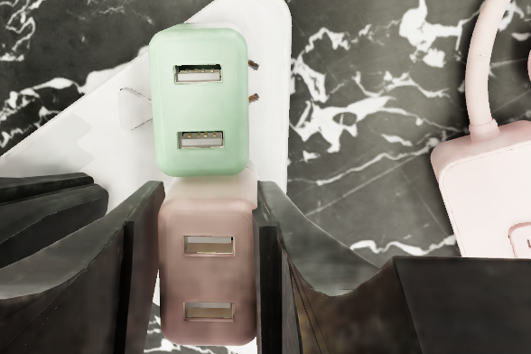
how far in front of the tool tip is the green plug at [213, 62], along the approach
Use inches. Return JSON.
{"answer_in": 0.4}

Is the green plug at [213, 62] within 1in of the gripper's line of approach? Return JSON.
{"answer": false}

